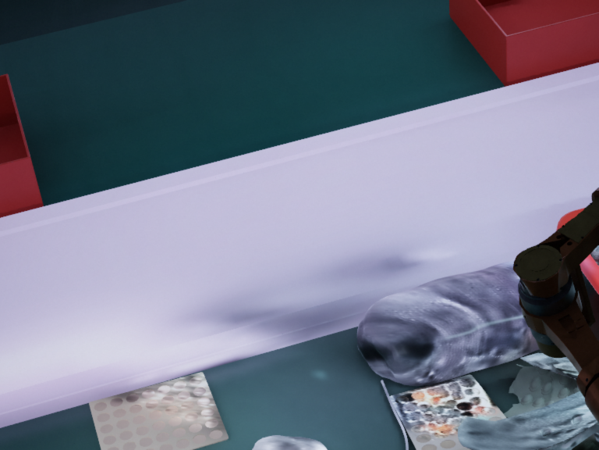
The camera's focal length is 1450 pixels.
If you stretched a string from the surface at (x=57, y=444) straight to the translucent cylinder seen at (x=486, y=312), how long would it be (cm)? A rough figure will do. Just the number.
72
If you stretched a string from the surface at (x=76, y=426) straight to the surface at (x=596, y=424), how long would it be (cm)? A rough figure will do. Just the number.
83
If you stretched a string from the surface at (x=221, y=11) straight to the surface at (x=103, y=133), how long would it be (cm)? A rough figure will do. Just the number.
51
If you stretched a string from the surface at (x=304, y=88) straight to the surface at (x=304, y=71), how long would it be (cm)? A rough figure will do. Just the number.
7
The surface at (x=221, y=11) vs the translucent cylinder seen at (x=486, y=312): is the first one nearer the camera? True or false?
False.
